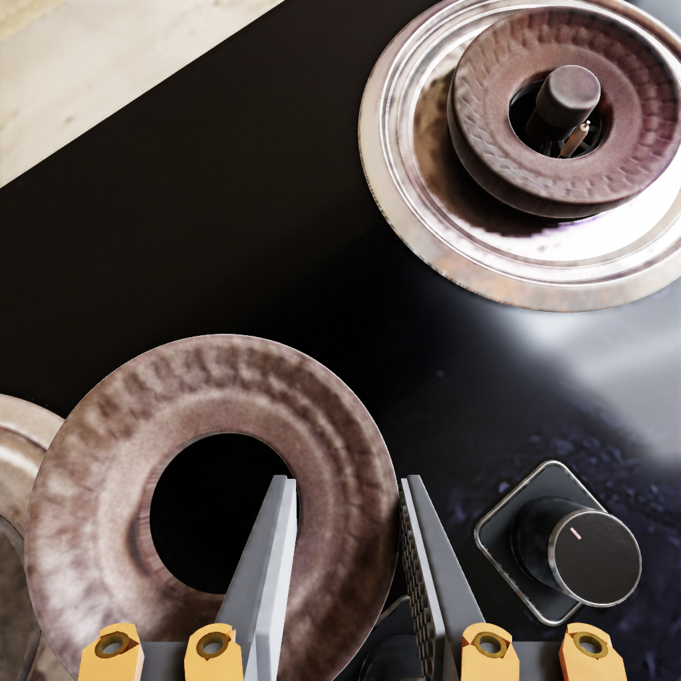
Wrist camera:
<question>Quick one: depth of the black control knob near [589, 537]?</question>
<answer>19.0 cm.</answer>
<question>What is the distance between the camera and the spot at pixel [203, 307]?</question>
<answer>25.7 cm.</answer>
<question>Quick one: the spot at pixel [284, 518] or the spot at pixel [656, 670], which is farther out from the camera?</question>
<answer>The spot at pixel [656, 670].</answer>
